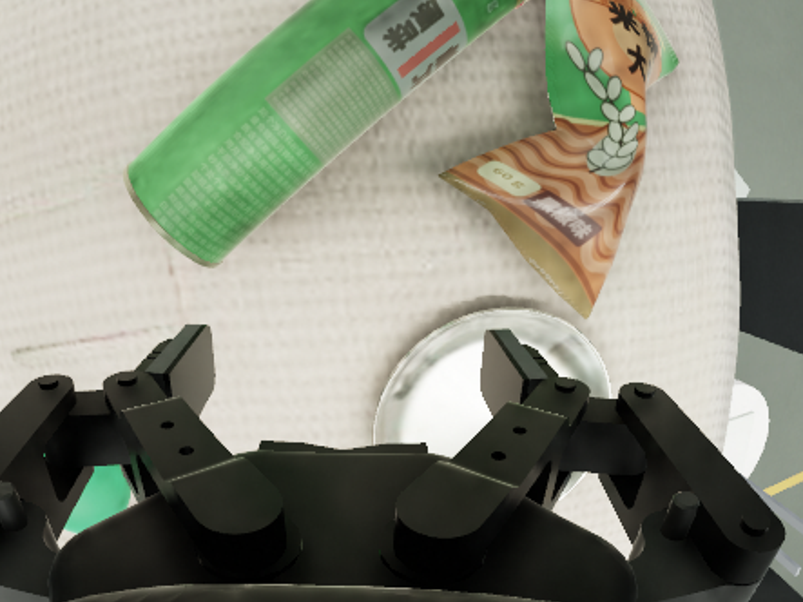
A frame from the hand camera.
**How much more must the gripper move forward for its fingers to be level with the green chips can at (299, 67), in cm?**
About 5.5cm

**What move in the gripper's own frame would carry the fingertips to the snack bag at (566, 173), in cm?**
9.9cm to the right, 5.2cm up, 7.2cm forward

**how much do we translate the arm in the plane at right angles to the fingers to target the green chips can at (299, 67)
Measure in cm.**
1.9cm to the left, 9.4cm up

**what correction lines the end effector up with the spot at (464, 430)? horizontal and vertical
Measure in cm.**
6.4cm to the right, 9.6cm down

**If I wanted my jaws lined up with the spot at (568, 338), how far would I slide sideways, in cm?**
11.9cm to the right

